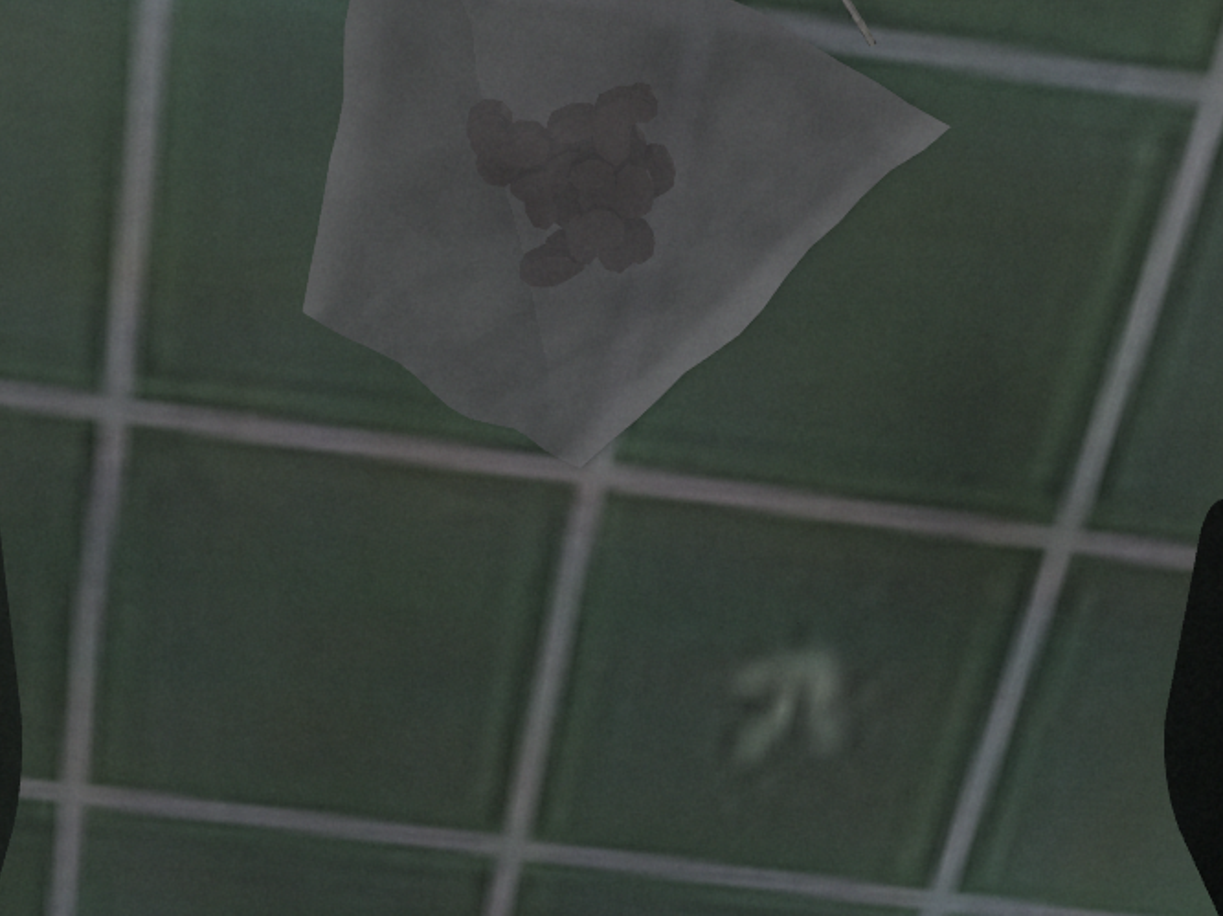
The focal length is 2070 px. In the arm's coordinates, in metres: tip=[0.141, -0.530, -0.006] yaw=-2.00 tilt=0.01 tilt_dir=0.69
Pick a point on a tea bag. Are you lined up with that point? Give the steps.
Tea bag: pixel (511, 191)
Going straight down, the gripper lands at: (553, 152)
Gap right in the picture ~ -0.004 m
Gap up in the picture ~ -0.002 m
Picture right, in the arm's axes = (cos(yaw), sin(yaw)) = (cos(-2.00), sin(-2.00)) = (-0.416, -0.909)
Picture up, in the arm's axes = (-sin(yaw), cos(yaw)) = (0.909, -0.416)
Move = gap right * picture right + gap up * picture up = -0.004 * (-0.416, -0.909) + (-0.002) * (0.909, -0.416) = (0.000, 0.004) m
New position = tip + move = (0.141, -0.530) + (0.000, 0.004) = (0.141, -0.526) m
Length of the move = sqrt(0.000**2 + 0.004**2) = 0.004 m
Lined up (within 0.02 m)? 0.004 < 0.02, so yes
